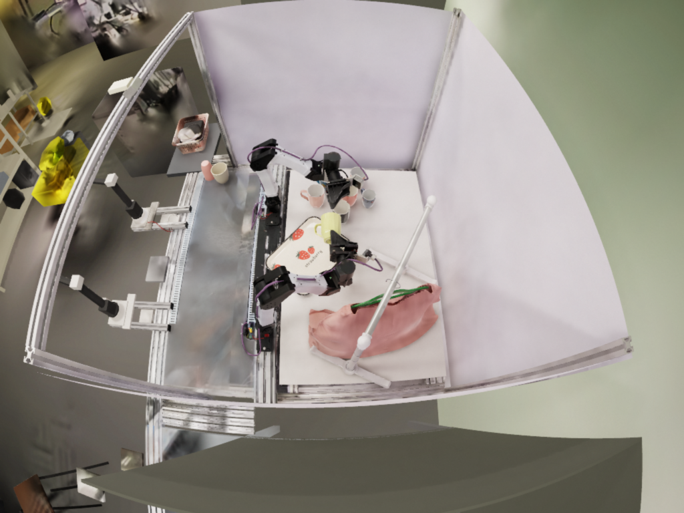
Please report the distance between the lens and the salmon basket at [190, 151].
Around 173cm.

I'd like to know the distance between the salmon basket at [190, 151] and the yellow green mug at [326, 219].
Around 111cm.

Depth to the yellow green mug at [326, 219], please.
Around 126cm.

Estimate the distance between the camera and the light pink mug at [316, 191].
Around 157cm.

